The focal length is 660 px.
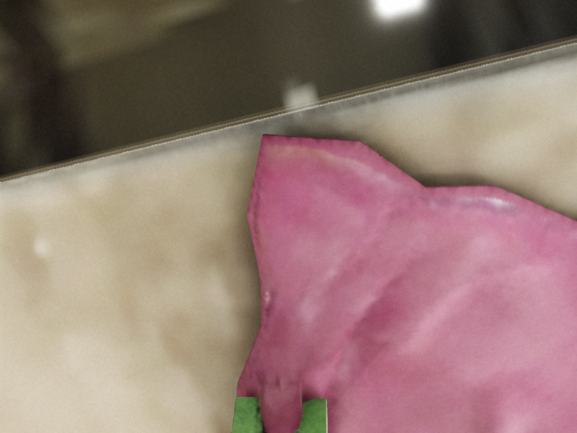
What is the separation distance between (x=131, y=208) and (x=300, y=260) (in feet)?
0.153

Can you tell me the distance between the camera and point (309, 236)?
15.1 cm

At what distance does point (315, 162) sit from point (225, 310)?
52 mm

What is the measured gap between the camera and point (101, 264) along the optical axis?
0.171m

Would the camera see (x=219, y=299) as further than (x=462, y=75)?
Yes

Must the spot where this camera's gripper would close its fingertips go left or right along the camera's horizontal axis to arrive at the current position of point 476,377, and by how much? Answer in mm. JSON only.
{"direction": "right", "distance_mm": 47}

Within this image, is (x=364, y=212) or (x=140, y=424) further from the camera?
(x=140, y=424)

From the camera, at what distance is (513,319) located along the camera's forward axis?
154mm

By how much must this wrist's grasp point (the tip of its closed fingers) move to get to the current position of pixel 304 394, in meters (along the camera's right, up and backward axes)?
(0.006, 0.012, 0.006)

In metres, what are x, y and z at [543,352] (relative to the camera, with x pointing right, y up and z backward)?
(0.061, -0.033, -0.157)

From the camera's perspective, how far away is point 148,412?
18.6 centimetres

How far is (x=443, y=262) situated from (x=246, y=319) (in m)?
0.056

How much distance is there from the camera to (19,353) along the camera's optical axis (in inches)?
7.11

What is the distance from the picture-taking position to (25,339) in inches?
7.05

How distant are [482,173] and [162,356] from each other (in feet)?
0.321

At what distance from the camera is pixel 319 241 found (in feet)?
0.494

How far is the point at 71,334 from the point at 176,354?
0.095 ft

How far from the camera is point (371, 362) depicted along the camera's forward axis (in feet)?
0.503

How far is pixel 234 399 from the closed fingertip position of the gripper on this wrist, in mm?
32

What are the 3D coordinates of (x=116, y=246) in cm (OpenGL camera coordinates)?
(-4.4, -0.8, -17.0)

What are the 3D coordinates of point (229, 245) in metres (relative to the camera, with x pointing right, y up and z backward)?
(-0.015, -0.007, -0.169)

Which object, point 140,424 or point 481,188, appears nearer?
point 481,188

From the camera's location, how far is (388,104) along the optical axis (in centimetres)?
15.7

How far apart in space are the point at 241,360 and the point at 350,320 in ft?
0.140
